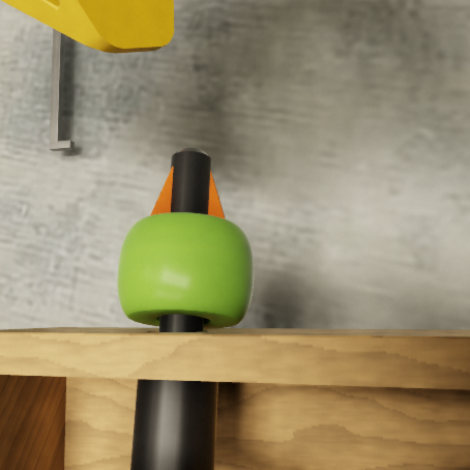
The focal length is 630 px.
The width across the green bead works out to 0.027m.
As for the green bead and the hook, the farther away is the hook.
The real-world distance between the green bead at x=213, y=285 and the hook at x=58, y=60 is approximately 0.141m.
